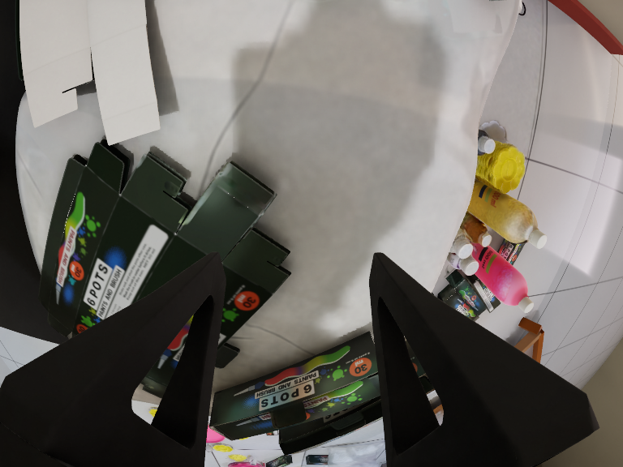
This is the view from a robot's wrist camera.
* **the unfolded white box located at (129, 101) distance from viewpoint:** 4.3 inches
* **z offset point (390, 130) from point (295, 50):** 1.1 inches
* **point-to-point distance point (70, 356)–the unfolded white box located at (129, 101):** 4.7 inches
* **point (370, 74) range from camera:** 5.2 inches
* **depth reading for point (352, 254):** 7.2 inches
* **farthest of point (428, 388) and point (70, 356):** point (428, 388)
